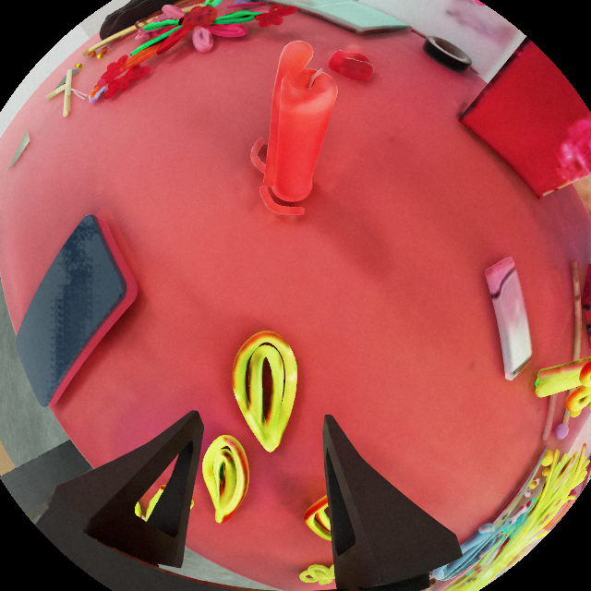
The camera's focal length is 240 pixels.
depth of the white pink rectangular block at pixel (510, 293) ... 11.6 cm
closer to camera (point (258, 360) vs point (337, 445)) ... point (337, 445)
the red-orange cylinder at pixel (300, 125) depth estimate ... 7.2 cm
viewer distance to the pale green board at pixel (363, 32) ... 13.8 cm
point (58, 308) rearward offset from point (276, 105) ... 3.6 cm
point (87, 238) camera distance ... 11.1 cm
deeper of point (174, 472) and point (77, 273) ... point (77, 273)
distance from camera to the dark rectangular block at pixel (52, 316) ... 10.8 cm
